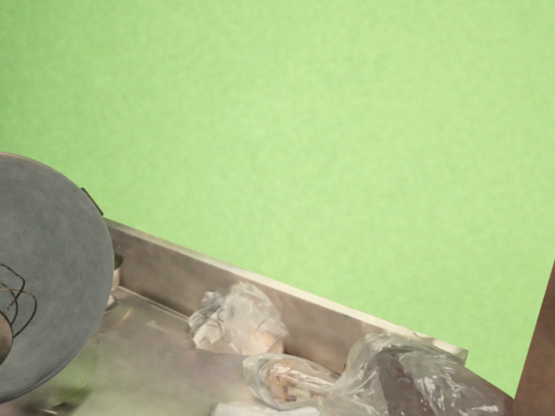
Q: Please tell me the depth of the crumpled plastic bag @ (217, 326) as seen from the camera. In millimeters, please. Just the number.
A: 1034
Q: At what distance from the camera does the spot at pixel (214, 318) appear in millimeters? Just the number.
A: 1046
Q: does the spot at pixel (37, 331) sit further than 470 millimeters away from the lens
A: yes
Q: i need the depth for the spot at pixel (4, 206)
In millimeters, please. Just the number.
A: 969
